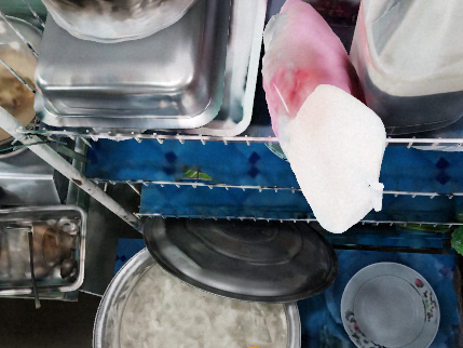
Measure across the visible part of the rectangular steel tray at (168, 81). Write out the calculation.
True size ≈ 24.1 cm
Edge pixels: (41, 42), (227, 46)
Size in pixels = √((227 − 41)² + (46 − 42)²) = 186 px
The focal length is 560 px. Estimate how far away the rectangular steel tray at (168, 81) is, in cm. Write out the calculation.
Distance from the camera = focal length × true size / size in pixels = 560 × 24.1 / 186 = 72.6 cm
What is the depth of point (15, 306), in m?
1.972
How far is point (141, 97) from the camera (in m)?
0.691
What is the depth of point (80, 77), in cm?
69.2
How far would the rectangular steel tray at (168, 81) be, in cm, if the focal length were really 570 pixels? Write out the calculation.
Distance from the camera = focal length × true size / size in pixels = 570 × 24.1 / 186 = 73.9 cm
